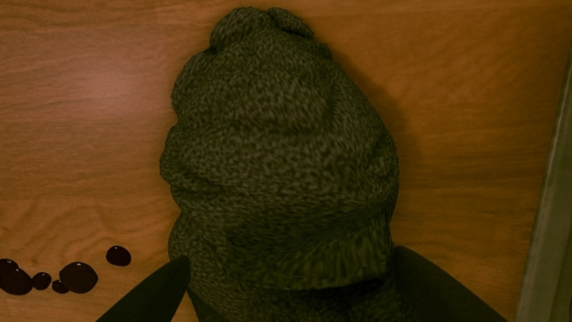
Distance and direction, both horizontal and vertical, from the gripper's aim to point <458, 126> (inches)? No need to be exact. Write numbers in words. right by four inches / up by two inches
wrist cam says up or down from the gripper's centerline for the spill drop at pixel <16, 285>? down
If the end effector travels 3.5 inches straight along where it's pointed, does it stop short of the spill drop at pixel <16, 285>? Return a boolean. false
What's the left-right separation from the fingertips to the spill drop at pixel <16, 285> (inches)? No need to be exact. Write numbers in words. left by seven inches
